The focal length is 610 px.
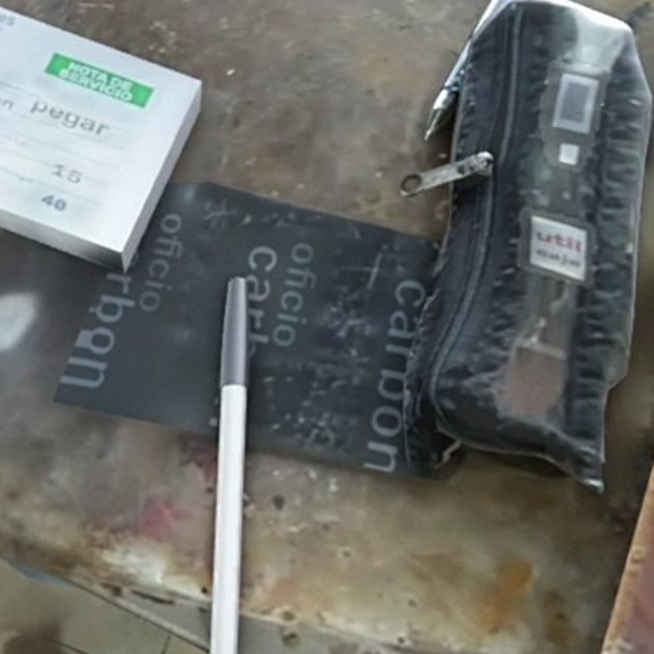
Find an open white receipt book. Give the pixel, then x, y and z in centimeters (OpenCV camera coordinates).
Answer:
(49, 179), at (-12.1, -6.2, 26.6)

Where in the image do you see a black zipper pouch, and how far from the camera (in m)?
(543, 326), 0.256 m

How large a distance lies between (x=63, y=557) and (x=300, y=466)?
0.104 meters

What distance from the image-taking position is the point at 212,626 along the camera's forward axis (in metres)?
0.210

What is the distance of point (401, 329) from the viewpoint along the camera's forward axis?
0.282 metres

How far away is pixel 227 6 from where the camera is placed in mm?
337

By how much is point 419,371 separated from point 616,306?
0.256 feet

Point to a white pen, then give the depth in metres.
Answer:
(230, 530), 0.222 metres

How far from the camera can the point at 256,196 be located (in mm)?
296

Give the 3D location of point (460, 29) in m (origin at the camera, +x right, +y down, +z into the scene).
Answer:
(0.055, -0.132, 0.353)

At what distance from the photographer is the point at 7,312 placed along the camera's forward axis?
25.3cm

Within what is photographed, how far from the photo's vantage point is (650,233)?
1.062ft

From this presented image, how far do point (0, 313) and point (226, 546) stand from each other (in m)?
0.142

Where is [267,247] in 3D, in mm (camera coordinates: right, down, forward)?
(-30, -32, 287)

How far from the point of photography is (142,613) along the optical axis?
0.211m

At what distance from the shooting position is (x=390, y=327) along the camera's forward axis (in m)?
0.281
